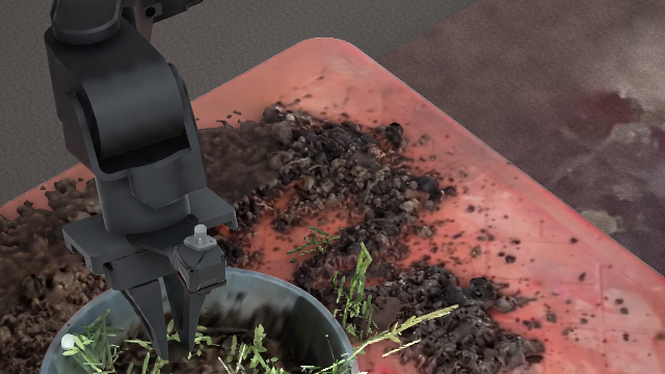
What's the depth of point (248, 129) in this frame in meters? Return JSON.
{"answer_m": 1.59}
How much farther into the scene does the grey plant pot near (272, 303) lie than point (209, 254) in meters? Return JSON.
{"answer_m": 0.22}
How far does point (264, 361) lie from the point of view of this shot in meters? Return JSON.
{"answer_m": 1.32}
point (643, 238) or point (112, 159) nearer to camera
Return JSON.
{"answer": "point (112, 159)"}
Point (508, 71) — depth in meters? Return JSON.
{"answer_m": 2.79}
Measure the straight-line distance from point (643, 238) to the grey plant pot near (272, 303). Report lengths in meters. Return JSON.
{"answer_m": 1.31}
